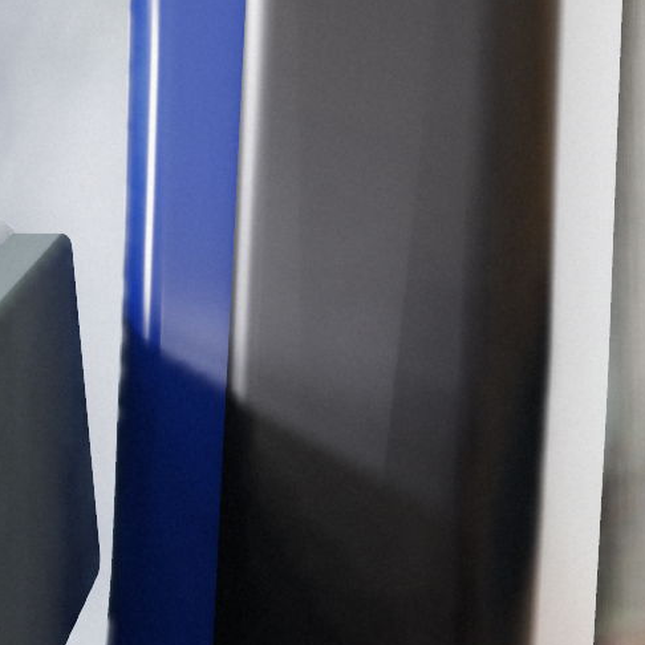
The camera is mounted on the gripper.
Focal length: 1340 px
point [409, 416] range from camera:
62 mm.
point [288, 219] depth:
64 mm.
point [40, 536] depth (from camera):
72 mm.
point [438, 166] z distance from camera:
61 mm.
lens-to-point [240, 567] distance:
65 mm.
point [327, 252] camera distance:
63 mm.
point [81, 550] distance from viewpoint:
79 mm.
